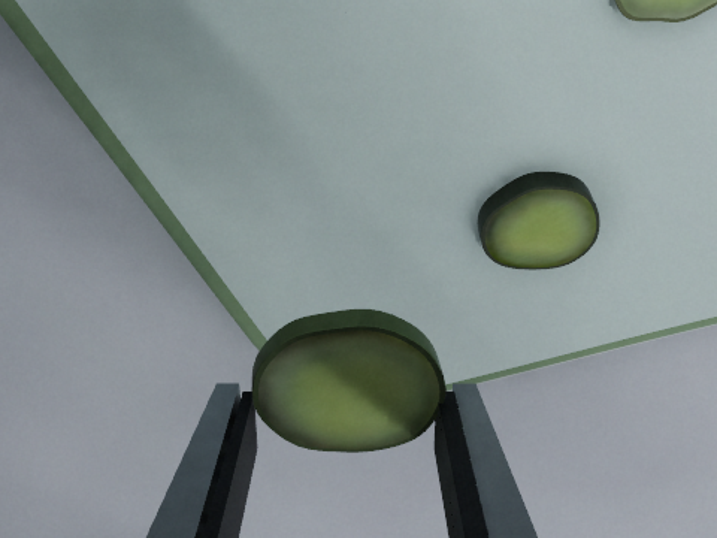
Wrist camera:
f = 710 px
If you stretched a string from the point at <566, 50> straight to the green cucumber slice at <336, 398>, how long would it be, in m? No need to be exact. 0.10m.
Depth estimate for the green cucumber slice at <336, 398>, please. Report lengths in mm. 121mm.
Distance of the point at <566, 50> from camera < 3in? No.
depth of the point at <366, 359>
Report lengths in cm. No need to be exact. 11cm.
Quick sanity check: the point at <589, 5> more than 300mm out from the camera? No.
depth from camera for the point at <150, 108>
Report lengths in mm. 175mm.
